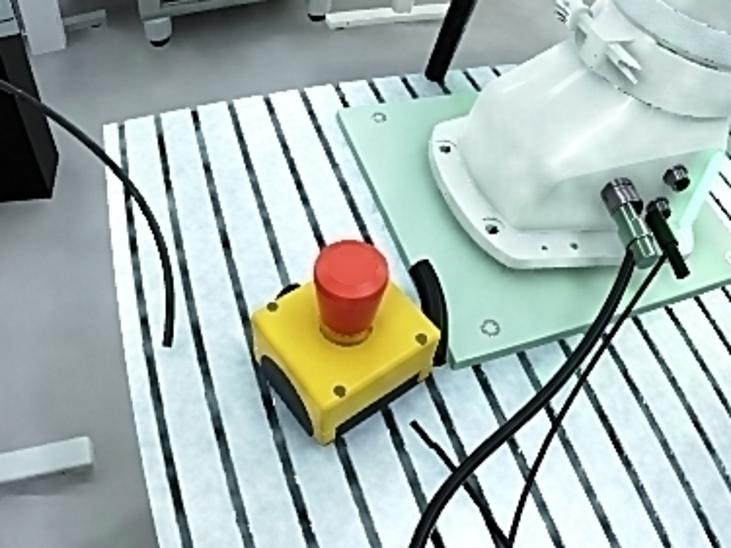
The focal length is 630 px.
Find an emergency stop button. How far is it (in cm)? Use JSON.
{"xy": [340, 371], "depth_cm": 30.4}
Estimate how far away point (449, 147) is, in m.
0.464
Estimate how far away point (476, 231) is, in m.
0.404
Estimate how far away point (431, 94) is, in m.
0.533
